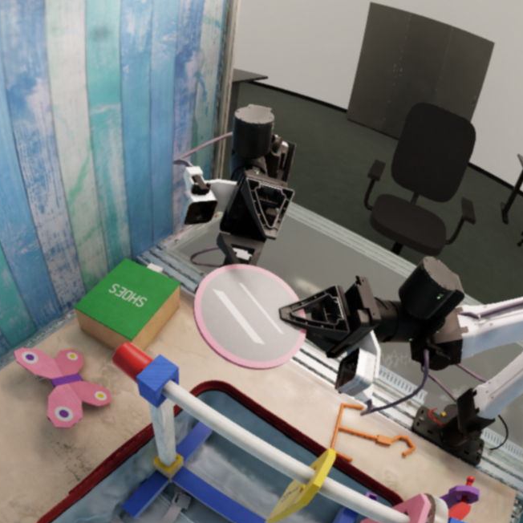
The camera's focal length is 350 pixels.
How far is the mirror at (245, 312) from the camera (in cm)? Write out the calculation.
Real size ≈ 12.8 cm
Endpoints: (207, 275), (291, 358)
Size in pixels = √((291 - 207)² + (358 - 275)²) = 118 px
Depth = focal length · real size / size in pixels = 350 · 12.8 / 118 = 38.0 cm
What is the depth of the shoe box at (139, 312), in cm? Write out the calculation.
Real size ≈ 17.4 cm
Endpoints: (100, 282), (161, 330)
Size in pixels = √((161 - 100)² + (330 - 282)²) = 78 px
Depth = focal length · real size / size in pixels = 350 · 17.4 / 78 = 78.1 cm
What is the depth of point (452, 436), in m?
0.545
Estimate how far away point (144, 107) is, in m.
0.717
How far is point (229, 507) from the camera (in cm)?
44.9
